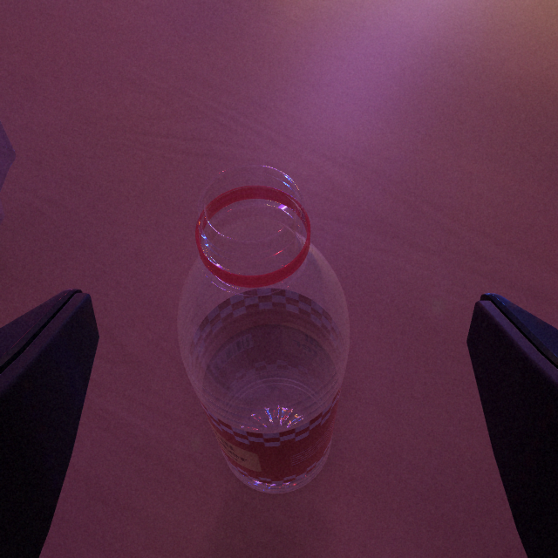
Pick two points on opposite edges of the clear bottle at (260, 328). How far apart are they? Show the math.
Actual span: about 5.7 cm
Endpoints: (177, 328), (349, 328)
Span in pixels = 349 - 177 = 172 px
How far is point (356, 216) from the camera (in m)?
0.418
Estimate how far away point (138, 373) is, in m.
0.355
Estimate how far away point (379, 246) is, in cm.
40.3
